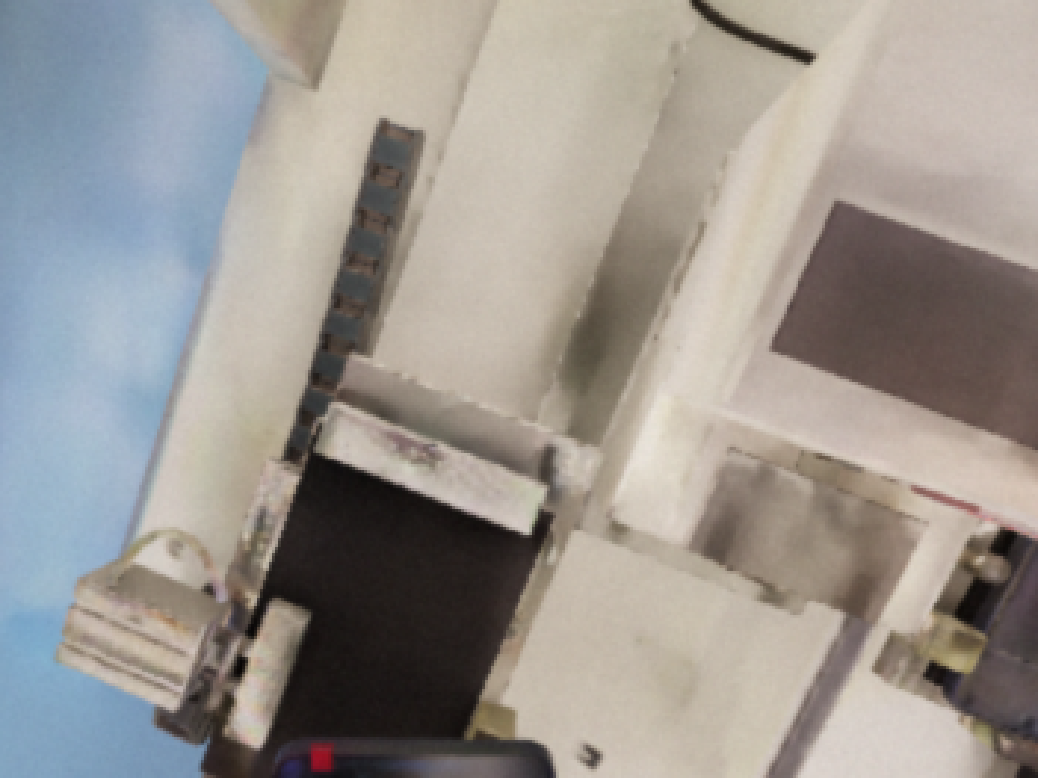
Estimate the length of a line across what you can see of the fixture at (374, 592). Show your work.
True size ≈ 19.4 cm
Opposite edges: (213, 725), (567, 436)
Apparent size = √((567 - 213)² + (725 - 436)²) = 457 px
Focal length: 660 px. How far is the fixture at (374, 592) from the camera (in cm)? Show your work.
Depth = focal length · true size / apparent size = 660 · 19.4 / 457 = 28.0 cm
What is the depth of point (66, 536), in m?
1.220
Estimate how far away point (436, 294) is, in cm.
32.2
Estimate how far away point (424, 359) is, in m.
0.326
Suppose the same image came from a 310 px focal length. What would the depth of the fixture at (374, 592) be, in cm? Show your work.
Depth = focal length · true size / apparent size = 310 · 19.4 / 457 = 13.2 cm
